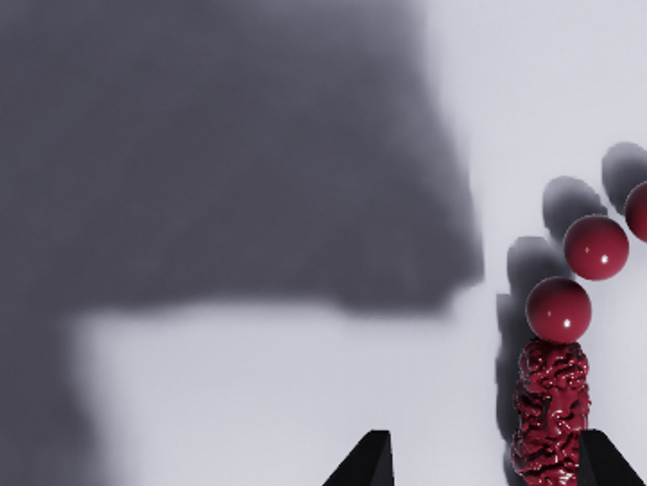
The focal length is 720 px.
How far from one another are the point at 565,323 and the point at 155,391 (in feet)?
0.262

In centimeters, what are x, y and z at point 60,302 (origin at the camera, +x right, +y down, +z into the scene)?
(-4.9, 1.0, 15.7)

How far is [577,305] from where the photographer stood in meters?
0.122

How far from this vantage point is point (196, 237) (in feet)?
0.491

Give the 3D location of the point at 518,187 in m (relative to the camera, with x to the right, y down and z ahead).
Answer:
(0.038, -0.011, 0.134)

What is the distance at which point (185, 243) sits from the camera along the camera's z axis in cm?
15.0

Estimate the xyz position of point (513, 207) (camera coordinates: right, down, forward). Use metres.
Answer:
(0.037, -0.007, 0.134)

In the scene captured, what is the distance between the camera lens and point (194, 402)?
0.152 meters

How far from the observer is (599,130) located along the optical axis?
0.129 meters

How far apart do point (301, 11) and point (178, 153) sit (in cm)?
3.7

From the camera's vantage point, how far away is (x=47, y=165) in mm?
156

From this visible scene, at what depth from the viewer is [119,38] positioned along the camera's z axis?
0.495ft

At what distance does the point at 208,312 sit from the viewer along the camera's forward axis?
15.0cm

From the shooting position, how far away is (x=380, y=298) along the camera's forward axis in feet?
0.465
